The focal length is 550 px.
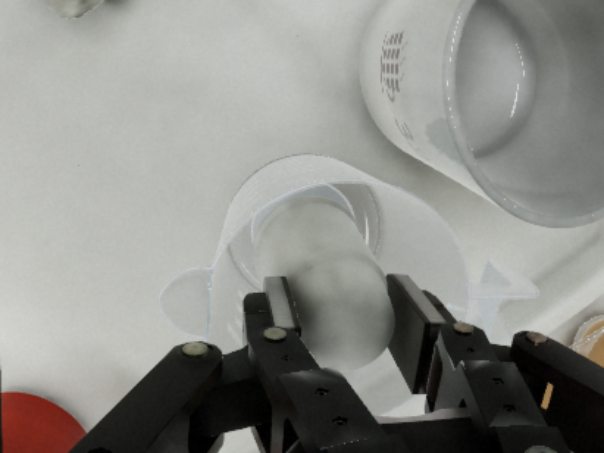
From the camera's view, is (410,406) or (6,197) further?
(410,406)

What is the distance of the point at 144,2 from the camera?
20.3cm

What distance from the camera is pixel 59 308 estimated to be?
23.5 centimetres

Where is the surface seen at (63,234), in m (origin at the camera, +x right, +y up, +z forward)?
(-0.104, -0.002, 0.226)

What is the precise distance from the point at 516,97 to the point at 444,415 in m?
0.171

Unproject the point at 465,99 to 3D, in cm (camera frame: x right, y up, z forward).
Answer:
(7.0, 5.5, 22.6)

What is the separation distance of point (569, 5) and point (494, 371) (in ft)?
0.447

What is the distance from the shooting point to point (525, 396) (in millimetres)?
96

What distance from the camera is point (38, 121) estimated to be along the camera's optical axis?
8.29 inches

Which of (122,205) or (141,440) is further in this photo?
(122,205)

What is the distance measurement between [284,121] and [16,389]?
187 millimetres

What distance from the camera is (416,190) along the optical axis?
0.242 m

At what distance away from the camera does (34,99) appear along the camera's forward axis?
0.208 m

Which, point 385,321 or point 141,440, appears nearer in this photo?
point 141,440

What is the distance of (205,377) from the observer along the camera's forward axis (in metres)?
0.108

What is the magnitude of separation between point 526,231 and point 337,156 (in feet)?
0.334

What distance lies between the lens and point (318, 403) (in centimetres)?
9.2
